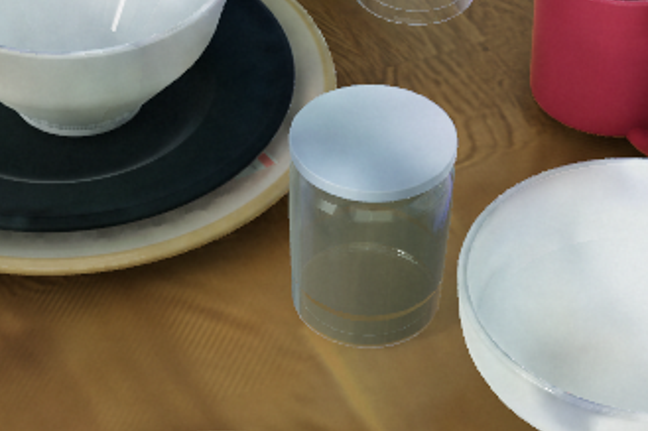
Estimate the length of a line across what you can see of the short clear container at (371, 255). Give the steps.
Physical size ≈ 6.5 cm
Edge pixels: (291, 252), (444, 259)
Size in the image = √((444 − 291)² + (259 − 252)²) = 153 px
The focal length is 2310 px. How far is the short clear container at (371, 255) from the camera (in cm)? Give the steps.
Depth = focal length × physical size ÷ size in the image = 2310 × 6.5 ÷ 153 = 98.1 cm
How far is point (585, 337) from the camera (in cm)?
98.8
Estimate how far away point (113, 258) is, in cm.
100.6
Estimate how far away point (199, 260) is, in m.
1.04
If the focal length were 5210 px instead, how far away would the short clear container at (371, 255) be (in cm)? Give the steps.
Depth = focal length × physical size ÷ size in the image = 5210 × 6.5 ÷ 153 = 221.3 cm
